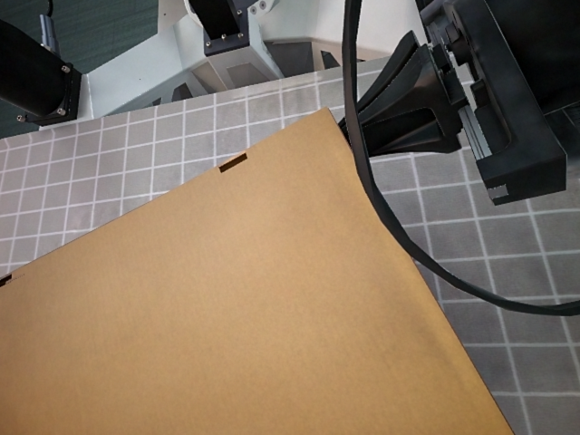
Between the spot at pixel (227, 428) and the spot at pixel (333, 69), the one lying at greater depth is the spot at pixel (333, 69).
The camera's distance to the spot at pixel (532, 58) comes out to 80 mm.
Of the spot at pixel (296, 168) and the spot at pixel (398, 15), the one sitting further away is the spot at pixel (398, 15).
